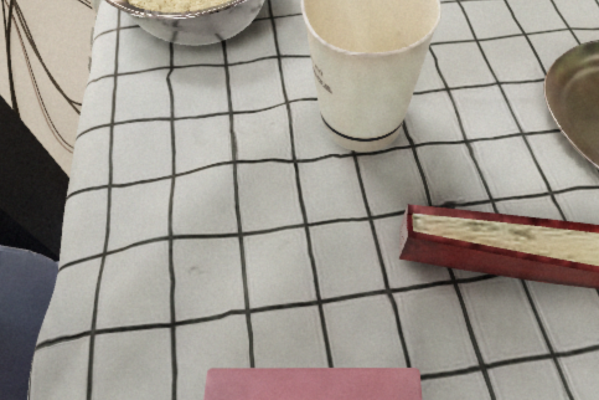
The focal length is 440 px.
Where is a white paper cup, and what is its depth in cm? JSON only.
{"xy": [356, 77], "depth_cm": 22.4}
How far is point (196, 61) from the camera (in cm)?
31.7
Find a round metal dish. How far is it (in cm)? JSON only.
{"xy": [589, 95], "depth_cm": 31.4}
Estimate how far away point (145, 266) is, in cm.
23.7
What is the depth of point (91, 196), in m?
0.265
